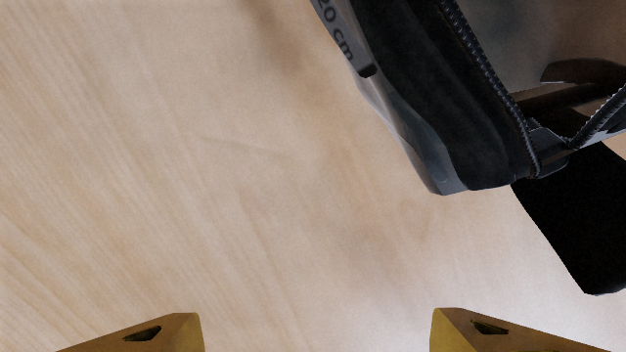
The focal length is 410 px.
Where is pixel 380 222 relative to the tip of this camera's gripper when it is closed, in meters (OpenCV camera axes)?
(0.026, -0.016, 0.073)

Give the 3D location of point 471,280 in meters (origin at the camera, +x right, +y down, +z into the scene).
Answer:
(0.068, 0.044, 0.176)

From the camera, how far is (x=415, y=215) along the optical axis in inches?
6.41

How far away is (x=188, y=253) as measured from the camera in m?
0.174

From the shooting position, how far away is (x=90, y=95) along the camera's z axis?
0.144m

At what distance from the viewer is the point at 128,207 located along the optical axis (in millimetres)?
164

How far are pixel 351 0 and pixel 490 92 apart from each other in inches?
1.08

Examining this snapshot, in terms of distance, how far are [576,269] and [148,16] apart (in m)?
0.134

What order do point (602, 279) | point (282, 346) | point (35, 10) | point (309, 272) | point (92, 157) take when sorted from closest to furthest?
1. point (602, 279)
2. point (35, 10)
3. point (92, 157)
4. point (309, 272)
5. point (282, 346)

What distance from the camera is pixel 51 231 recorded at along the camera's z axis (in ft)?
0.559

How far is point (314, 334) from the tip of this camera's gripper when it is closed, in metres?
0.109

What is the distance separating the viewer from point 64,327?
19.5 cm

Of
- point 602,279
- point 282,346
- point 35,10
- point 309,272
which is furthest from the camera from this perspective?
point 282,346

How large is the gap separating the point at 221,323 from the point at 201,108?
0.337ft

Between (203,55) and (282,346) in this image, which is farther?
(282,346)

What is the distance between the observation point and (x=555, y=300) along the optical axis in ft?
0.592

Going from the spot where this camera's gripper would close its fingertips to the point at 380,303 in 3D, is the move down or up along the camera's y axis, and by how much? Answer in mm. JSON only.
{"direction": "down", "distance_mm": 23}

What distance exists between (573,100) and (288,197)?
3.85 inches

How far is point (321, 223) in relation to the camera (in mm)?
165

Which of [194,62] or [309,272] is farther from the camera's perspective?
[309,272]

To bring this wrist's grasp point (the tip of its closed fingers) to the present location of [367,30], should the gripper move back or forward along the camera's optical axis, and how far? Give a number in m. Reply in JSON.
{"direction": "back", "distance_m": 0.024}

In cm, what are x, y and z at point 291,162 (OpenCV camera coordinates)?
(-0.8, -0.5, 15.4)

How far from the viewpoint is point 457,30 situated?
6.1cm

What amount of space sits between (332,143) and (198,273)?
0.083m

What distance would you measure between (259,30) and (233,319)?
5.01 inches

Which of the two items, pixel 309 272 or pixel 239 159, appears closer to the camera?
pixel 239 159

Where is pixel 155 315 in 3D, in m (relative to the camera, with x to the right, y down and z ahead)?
(-0.072, 0.064, 0.190)
